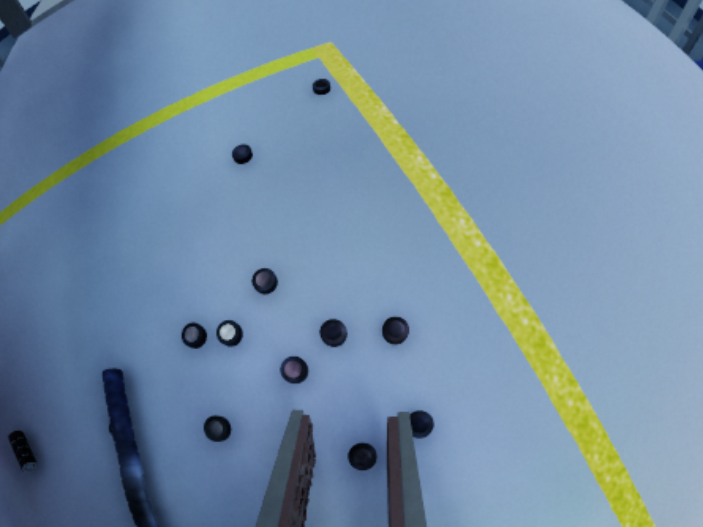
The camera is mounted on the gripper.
> What is the distance that the fingertips are from the spot at (329,453)?
A) 3cm B) 8cm C) 5cm
A) 3cm
> Would a 4.9cm advance of the TCP along its approach vector fall short of the spot at (662,194)?
A) No B) Yes
B) Yes
> what's the forward distance to the spot at (402,190) from the fingertips along the tool axis
A) 3cm B) 6cm C) 17cm D) 10cm
D) 10cm
